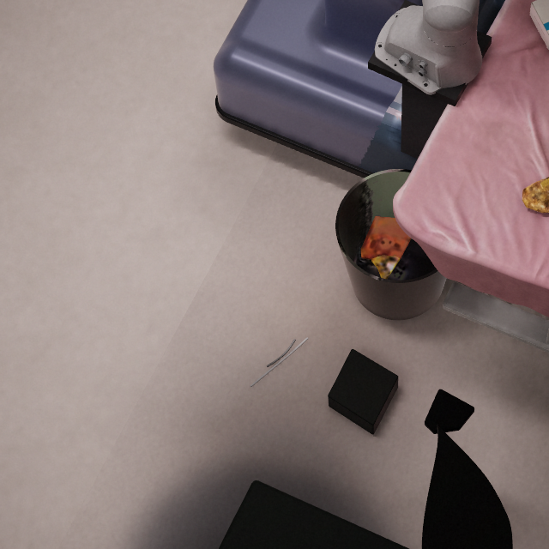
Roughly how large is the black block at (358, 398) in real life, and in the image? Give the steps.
Real size ≈ 14.7 cm
Edges: (348, 419), (377, 363)
Size in pixels = √((377 - 348)² + (419 - 363)²) = 63 px
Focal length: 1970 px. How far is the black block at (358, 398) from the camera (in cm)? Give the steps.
Distance = focal length × real size / size in pixels = 1970 × 14.7 / 63 = 459.7 cm
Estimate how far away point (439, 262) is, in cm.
400.7
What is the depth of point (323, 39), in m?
4.552
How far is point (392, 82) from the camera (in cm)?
450.9
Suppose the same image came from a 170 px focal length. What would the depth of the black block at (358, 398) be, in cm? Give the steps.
Distance = focal length × real size / size in pixels = 170 × 14.7 / 63 = 39.7 cm
